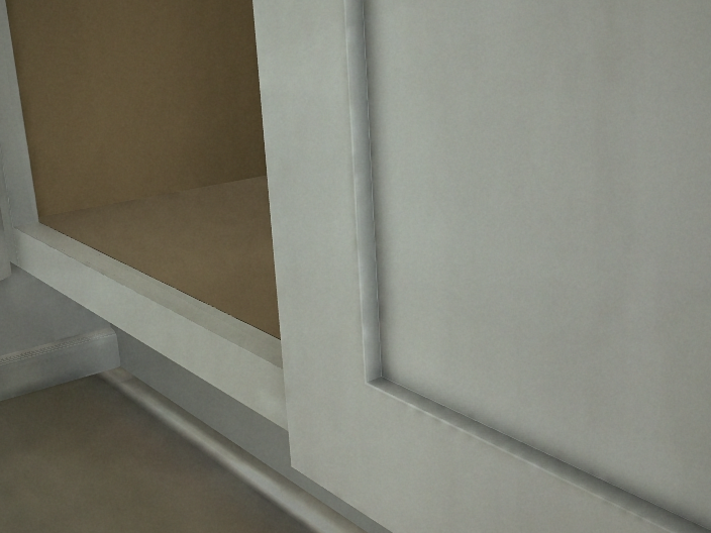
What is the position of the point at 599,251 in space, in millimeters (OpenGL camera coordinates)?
(63, 4, -245)

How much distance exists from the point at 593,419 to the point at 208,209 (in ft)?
1.617

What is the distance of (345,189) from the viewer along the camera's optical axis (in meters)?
0.319

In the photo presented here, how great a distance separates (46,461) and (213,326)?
0.238m

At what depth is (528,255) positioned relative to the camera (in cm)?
26.6

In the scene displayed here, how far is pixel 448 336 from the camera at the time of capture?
302 mm

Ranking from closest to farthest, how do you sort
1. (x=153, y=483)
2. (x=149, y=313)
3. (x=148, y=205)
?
(x=149, y=313), (x=153, y=483), (x=148, y=205)

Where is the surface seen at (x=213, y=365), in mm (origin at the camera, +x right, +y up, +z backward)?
(-70, -49, -474)

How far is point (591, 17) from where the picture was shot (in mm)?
231

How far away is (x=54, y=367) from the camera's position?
0.763 meters

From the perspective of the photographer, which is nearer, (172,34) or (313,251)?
(313,251)

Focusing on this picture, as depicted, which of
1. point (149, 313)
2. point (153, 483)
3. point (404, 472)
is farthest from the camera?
point (153, 483)

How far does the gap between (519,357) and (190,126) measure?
1.782 feet

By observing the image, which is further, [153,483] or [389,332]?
[153,483]

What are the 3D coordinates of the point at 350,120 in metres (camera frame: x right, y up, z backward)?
(-0.001, 0.047, -0.308)

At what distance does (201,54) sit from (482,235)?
0.534 metres

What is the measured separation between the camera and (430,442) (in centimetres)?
31.2

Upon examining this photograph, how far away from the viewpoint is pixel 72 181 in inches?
28.47

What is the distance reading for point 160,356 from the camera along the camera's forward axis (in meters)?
0.726

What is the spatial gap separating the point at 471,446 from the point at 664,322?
8.5 cm

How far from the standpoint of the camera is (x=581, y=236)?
0.249 m

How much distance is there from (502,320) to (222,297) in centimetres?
26.3

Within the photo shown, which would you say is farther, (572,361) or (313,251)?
(313,251)
